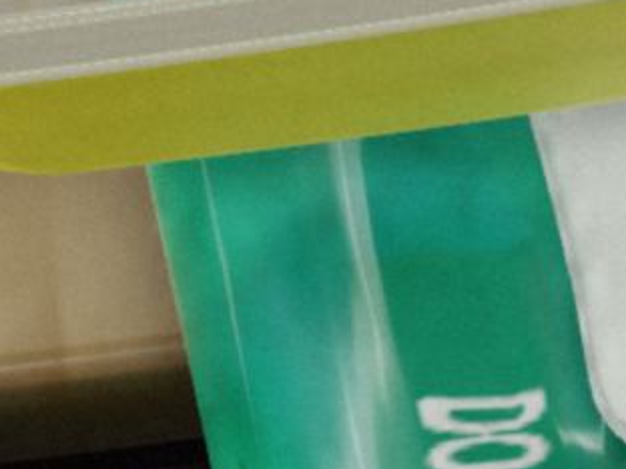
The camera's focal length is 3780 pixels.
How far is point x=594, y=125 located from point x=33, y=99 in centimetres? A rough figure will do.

7 centimeters.

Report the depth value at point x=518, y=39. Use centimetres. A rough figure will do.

38 centimeters.

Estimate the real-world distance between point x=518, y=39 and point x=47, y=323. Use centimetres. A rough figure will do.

11 centimeters.

